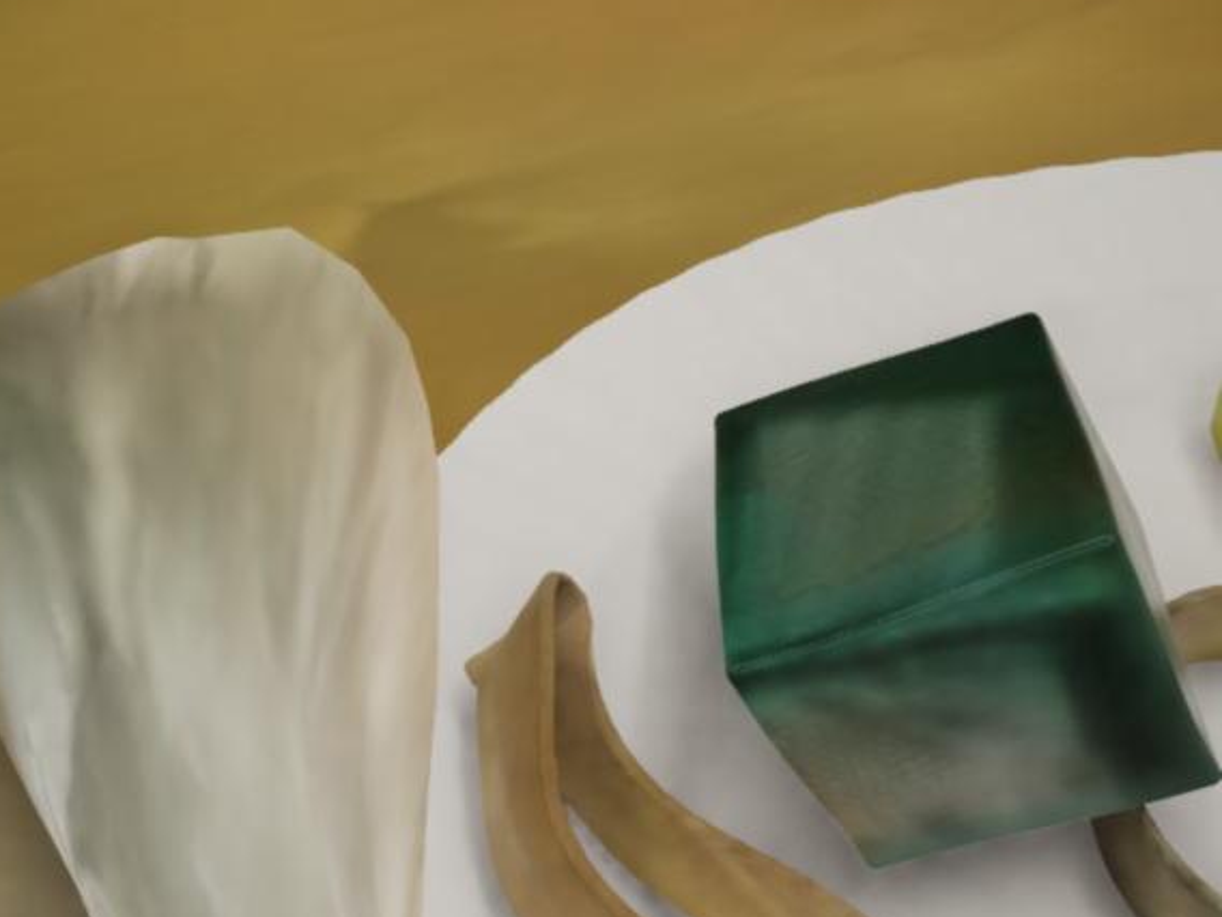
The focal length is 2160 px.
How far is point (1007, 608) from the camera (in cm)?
18.1
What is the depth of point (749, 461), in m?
0.21
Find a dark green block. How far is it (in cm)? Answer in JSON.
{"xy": [975, 575], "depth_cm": 18.1}
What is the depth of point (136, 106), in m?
0.33
